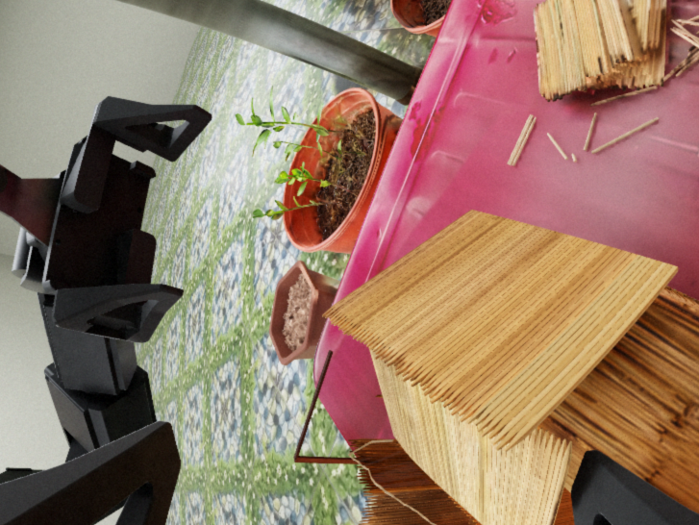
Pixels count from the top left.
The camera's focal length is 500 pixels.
So how much further back is the orange-brown plant pot located at 317,189 than the light brown wooden panel located at 483,285, then, in cm? A rough figure will do. Number only.
103
Give me the depth of the point at 597,57. [cm] A rough figure will do. Number only.
19
Given the point at 61,400 and the point at 463,440, return the one farther from the camera.
point at 61,400
Work out how far the orange-brown plant pot located at 317,189 is from the light brown wooden panel located at 483,285. [cm] A rough figure will do. Number only.
105
From this vantage point, how far off is the point at 364,285, in cm? A rough figure will do. Number only.
15
What's the distance from my viewpoint to the point at 486,509, in cm? A rough figure will do. Number only.
13
how far is the point at 486,509 from the point at 463,440 in real life
[cm] A rough figure will do. Number only.
3
Checking: how far is the point at 492,447 from the point at 550,333, in cm? A rough figure will do. Number only.
3
